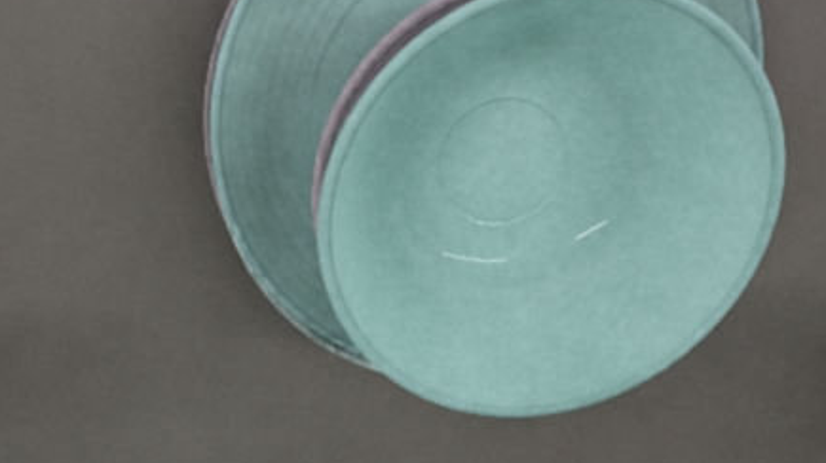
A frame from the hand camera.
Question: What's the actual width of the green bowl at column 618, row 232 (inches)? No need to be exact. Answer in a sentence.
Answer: From the image, the width of the green bowl at column 618, row 232 is estimated at 5 in.

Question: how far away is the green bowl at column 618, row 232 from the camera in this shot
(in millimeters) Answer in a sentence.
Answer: The depth of the green bowl at column 618, row 232 is 243 mm.

